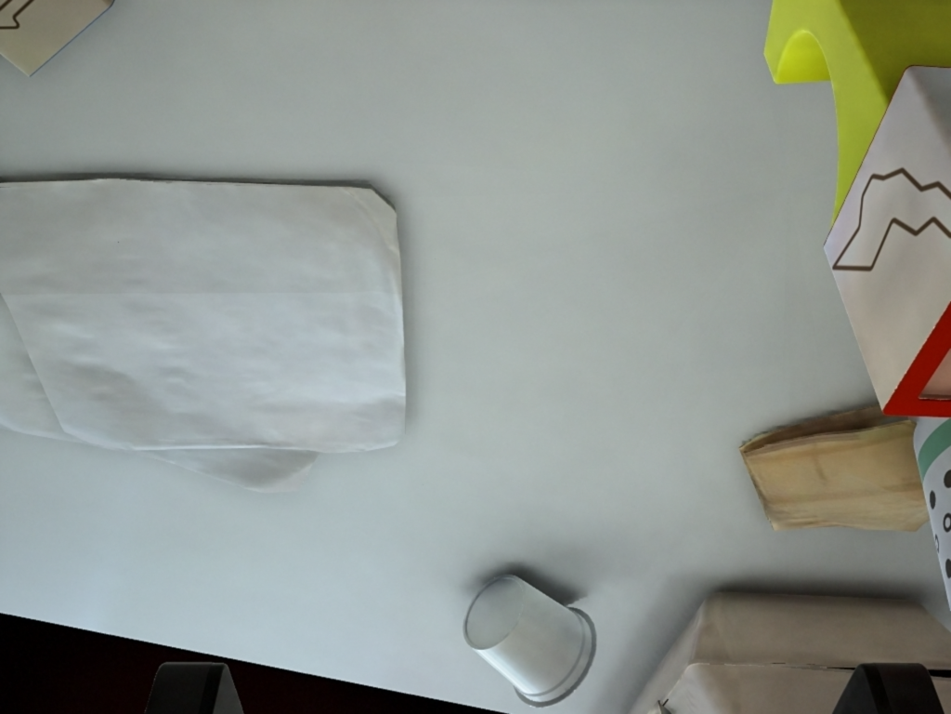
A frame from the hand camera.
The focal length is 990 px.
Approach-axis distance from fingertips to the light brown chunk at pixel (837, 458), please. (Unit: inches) 7.3in.
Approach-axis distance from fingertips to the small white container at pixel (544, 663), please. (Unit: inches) 6.7in.
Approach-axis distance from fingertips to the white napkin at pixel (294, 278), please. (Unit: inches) 7.1in.
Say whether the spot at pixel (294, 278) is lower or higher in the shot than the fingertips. Higher.
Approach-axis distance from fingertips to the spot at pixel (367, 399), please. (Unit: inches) 7.3in.
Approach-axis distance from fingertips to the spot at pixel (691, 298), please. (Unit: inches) 7.4in.
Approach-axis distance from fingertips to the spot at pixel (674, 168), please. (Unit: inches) 7.2in.
